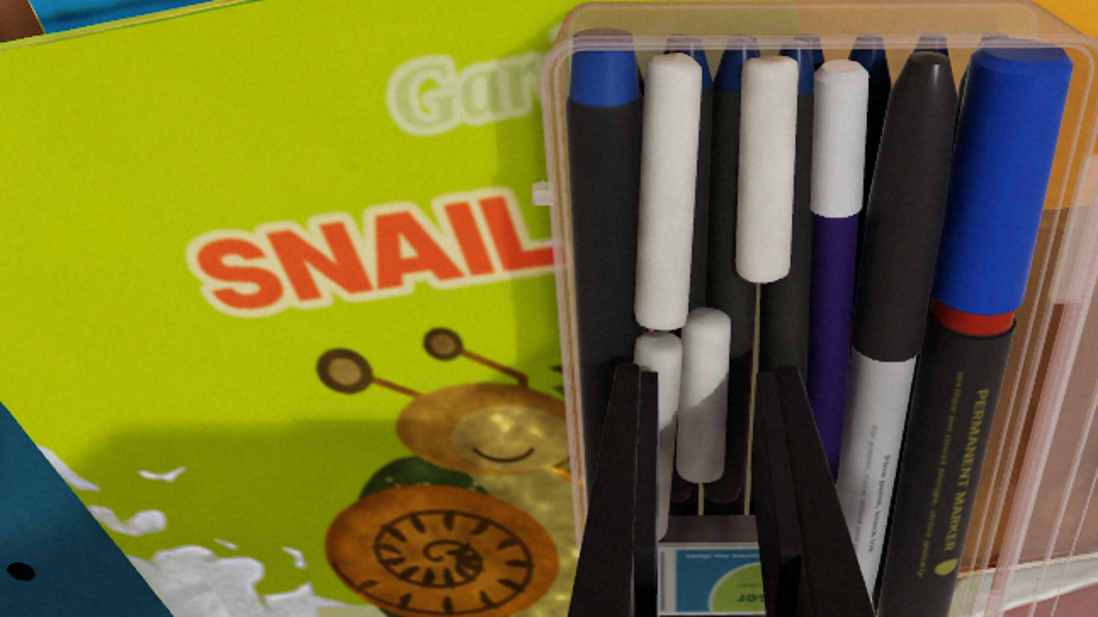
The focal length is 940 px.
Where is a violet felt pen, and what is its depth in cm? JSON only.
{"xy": [843, 208], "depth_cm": 15.2}
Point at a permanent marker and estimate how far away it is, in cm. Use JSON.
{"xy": [1017, 96], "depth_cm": 13.6}
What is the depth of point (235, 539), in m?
0.220
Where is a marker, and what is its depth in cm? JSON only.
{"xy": [920, 182], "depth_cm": 14.5}
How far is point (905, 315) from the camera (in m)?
0.158
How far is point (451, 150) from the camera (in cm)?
16.7
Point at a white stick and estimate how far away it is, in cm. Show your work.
Position in the image: (665, 305)
Edges: (661, 329), (674, 52)
Size in the image = sqrt((674 - 661)^2 + (329 - 52)^2) = 277 px
Real size: about 4.5 cm
Distance = focal length * real size / size in the image = 940 * 4.5 / 277 = 15.3 cm
